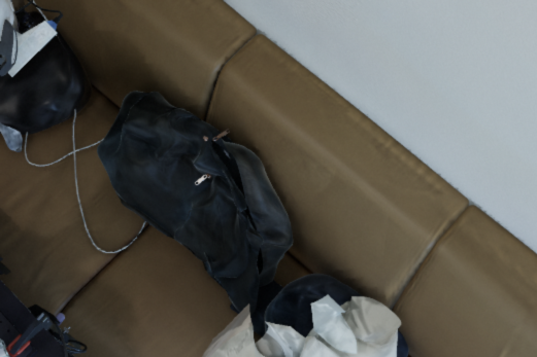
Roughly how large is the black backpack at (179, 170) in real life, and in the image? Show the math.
Physical span ≈ 49.6 cm
Opposite edges: (118, 114), (279, 261)
Span in pixels = √((279 − 118)² + (261 − 114)²) = 218 px
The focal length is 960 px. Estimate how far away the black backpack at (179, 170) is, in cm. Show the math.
Distance from the camera = focal length × physical span / span in pixels = 960 × 49.6 / 218 = 218.4 cm
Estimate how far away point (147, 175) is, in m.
2.14
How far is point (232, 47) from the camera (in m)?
2.05
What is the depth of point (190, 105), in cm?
215.6
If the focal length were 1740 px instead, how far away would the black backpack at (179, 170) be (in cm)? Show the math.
Distance from the camera = focal length × physical span / span in pixels = 1740 × 49.6 / 218 = 395.9 cm
